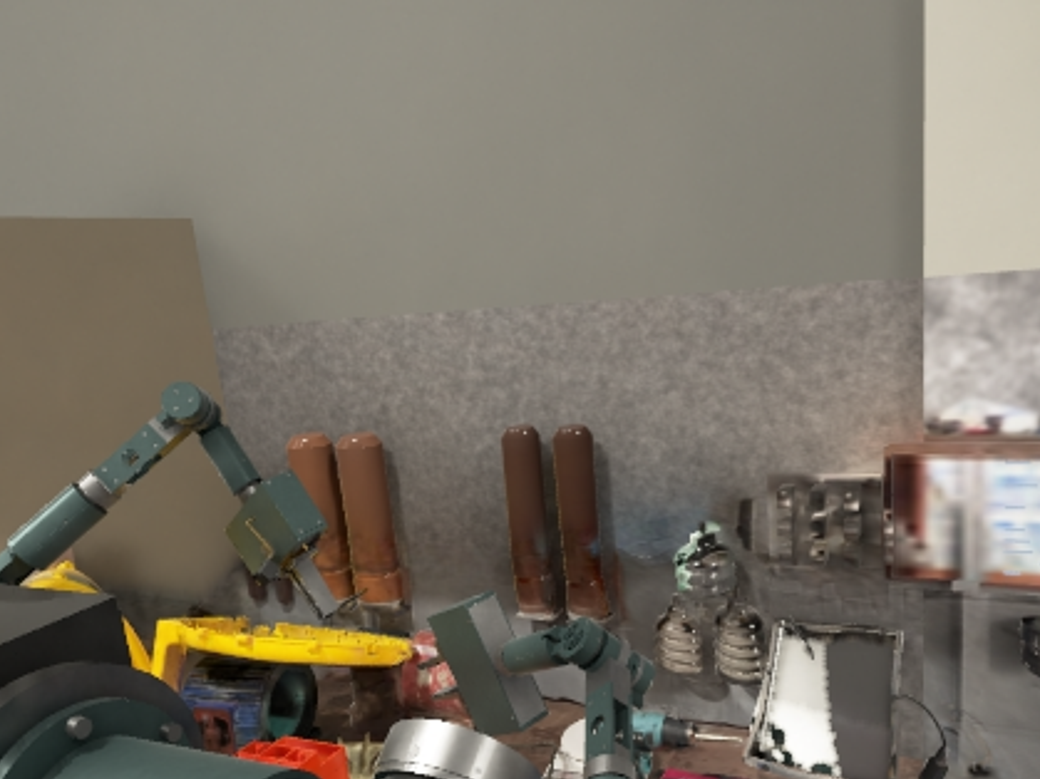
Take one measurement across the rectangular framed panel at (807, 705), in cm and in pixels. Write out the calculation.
True span: about 19.1 cm
Endpoints: (757, 702), (897, 712)
Apparent span = sqrt((897 - 757)^2 + (712 - 702)^2) = 140 px
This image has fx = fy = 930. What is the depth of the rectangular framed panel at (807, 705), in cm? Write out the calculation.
Depth = focal length * true span / apparent span = 930 * 19.1 / 140 = 126.9 cm
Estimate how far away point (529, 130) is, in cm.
138.7
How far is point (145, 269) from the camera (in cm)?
160.7
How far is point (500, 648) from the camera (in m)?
1.00
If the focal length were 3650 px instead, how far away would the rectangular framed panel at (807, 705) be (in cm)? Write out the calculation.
Depth = focal length * true span / apparent span = 3650 * 19.1 / 140 = 498.0 cm
